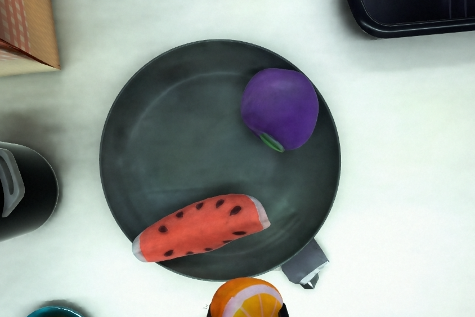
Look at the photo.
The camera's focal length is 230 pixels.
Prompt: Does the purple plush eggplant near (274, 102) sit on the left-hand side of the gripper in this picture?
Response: nope

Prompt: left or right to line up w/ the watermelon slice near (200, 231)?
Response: left

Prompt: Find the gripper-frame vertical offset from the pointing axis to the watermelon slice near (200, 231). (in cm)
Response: 5.0 centimetres up

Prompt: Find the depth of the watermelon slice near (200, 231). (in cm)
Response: approx. 22.2 centimetres

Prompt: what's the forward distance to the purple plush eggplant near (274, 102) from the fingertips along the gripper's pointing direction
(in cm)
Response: approx. 3.0 centimetres

